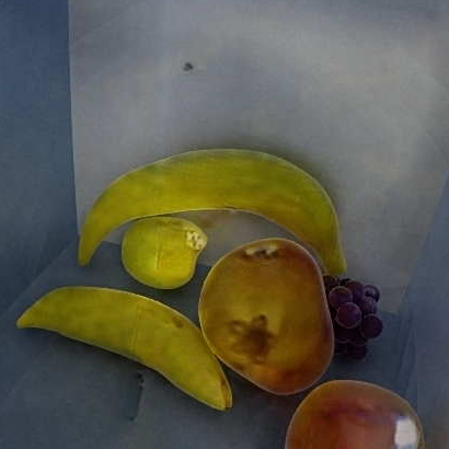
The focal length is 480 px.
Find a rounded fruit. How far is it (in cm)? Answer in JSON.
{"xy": [275, 336], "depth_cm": 22.6}
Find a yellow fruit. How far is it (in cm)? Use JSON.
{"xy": [190, 371], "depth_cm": 24.4}
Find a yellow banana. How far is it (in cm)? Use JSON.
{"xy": [286, 206], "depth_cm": 27.6}
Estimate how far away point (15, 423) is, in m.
0.248
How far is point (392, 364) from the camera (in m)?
0.290
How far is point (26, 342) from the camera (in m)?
0.298
